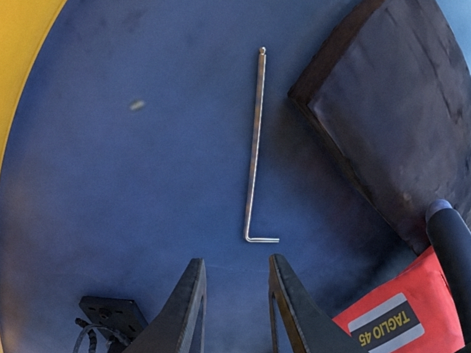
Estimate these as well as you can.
How long is a straight line from the fingertips to the brown wooden block seen at (428, 111)?
[A] 4 cm
[B] 27 cm
[C] 14 cm
[D] 7 cm
=> C
How much more forward travel do the fingers need to be level with the silver hex key seen at (260, 79)?
[A] 6 cm
[B] 12 cm
[C] 8 cm
[D] 4 cm
=> C
how far ahead of the gripper tips is the point at (298, 209) along its axis
[A] 13 cm
[B] 38 cm
[C] 22 cm
[D] 8 cm
=> D
